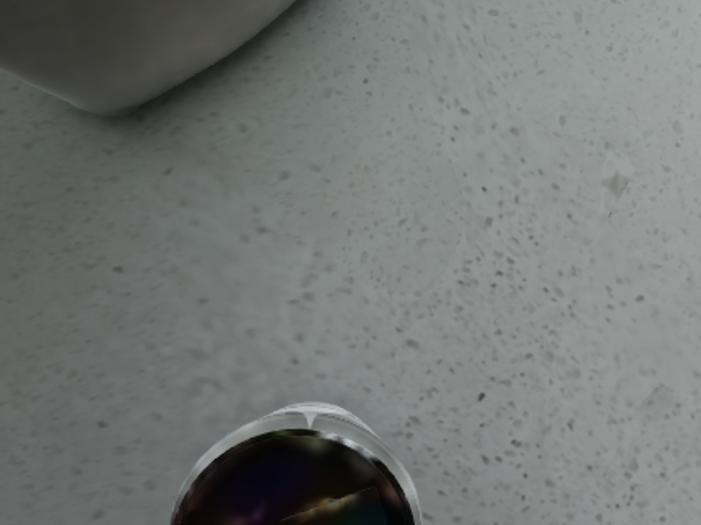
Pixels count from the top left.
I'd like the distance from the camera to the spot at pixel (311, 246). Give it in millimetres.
The depth is 324 mm.
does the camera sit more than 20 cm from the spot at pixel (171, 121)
Yes.
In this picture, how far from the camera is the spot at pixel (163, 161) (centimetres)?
Looks like 32.7 cm.
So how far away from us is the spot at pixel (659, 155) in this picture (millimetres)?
The depth is 337 mm.
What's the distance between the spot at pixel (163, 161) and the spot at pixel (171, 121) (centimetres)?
It comes to 1.9 cm.
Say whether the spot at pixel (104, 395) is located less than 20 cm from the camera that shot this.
No.
